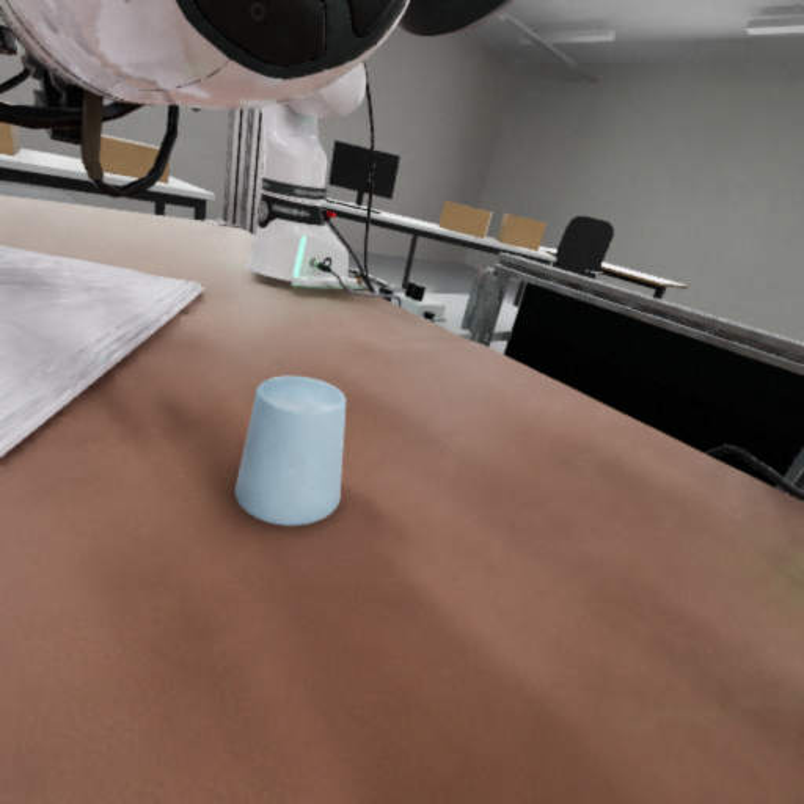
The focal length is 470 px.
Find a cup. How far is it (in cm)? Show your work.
Position in the image: (267, 489)
Opposite edges: (286, 525), (295, 377)
Span in pixels = √((295 - 286)² + (525 - 377)²) = 148 px
Actual span ≈ 10.2 cm
Distance = focal length × actual span / span in pixels = 470 × 10.2 / 148 = 32.4 cm
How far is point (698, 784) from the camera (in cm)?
21.9
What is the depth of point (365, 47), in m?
0.126
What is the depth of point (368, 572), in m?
0.293
